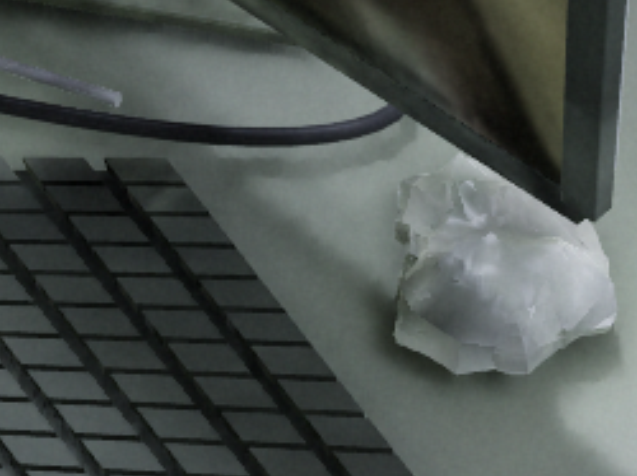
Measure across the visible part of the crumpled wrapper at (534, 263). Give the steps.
Real size ≈ 7.5 cm
Edge pixels: (403, 263), (608, 263)
Apparent size = 608 − 403 = 205 px
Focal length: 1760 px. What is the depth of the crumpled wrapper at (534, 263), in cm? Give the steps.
Distance = focal length × real size / apparent size = 1760 × 7.5 / 205 = 64.4 cm
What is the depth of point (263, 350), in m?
0.625
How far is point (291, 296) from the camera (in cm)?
66.8
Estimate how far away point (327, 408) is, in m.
0.611
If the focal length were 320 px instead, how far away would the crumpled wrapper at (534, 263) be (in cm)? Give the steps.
Distance = focal length × real size / apparent size = 320 × 7.5 / 205 = 11.7 cm
